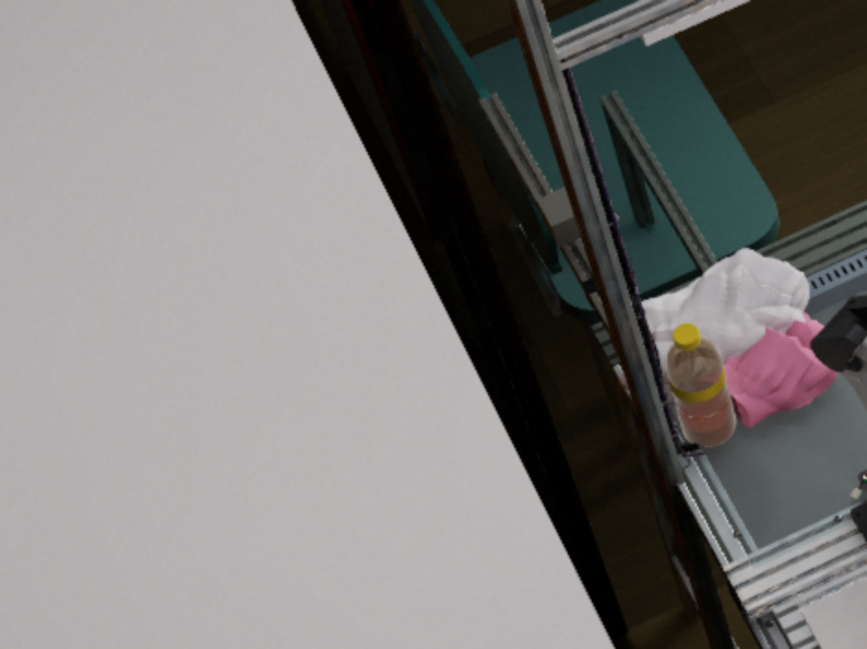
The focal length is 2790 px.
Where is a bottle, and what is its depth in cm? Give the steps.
Position in the image: (707, 426)
Opposite edges: (671, 391), (726, 378)
Apparent size = √((726 - 671)² + (391 - 378)²) = 57 px
True size ≈ 8.5 cm
Distance = focal length × true size / apparent size = 2790 × 8.5 / 57 = 416.1 cm
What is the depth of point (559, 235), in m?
4.095
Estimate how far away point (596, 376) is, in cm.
536.1
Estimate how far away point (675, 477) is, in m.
4.237
